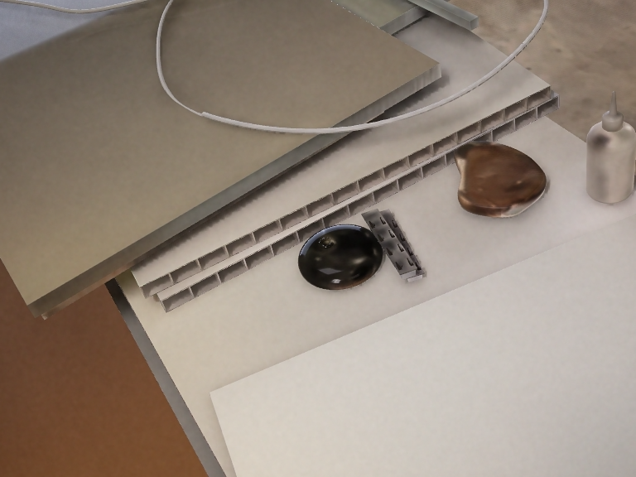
Find the depth of the grey toothed offcut at <398, 253>. [millimeters] Just the number.
829
If I'm looking through this camera, how far away is the black disc at <331, 260>? [millimeters] Just the number.
845
From this vantage point, how far off is the looped white cord at <232, 122>? [millimeters] Just the number.
931
How far off is the white glue bottle at <611, 157> from whoever took this picture? [millimeters] Just the number.
808
Please tell me the depth of the surface at <520, 269> as seen from the camera. [millimeters] Just the number.
787
How distant is the grey toothed offcut at <398, 253> from the white glue bottle at <611, 157>? [millimeters] Just the number.
217
Give me the depth of the surface at <558, 419>. [millimeters] Just the number.
669
